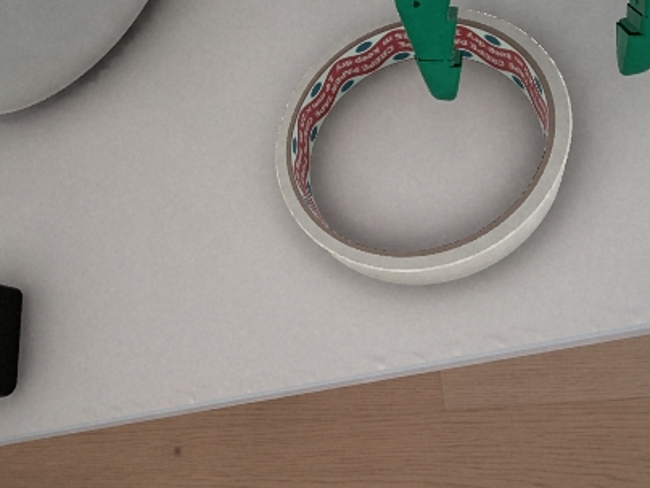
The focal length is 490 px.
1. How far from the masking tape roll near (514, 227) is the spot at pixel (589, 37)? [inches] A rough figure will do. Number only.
3
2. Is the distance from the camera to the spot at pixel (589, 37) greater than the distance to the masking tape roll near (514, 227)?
yes
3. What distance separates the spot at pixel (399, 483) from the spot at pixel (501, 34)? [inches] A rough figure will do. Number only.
32
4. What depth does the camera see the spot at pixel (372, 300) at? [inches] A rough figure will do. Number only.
6
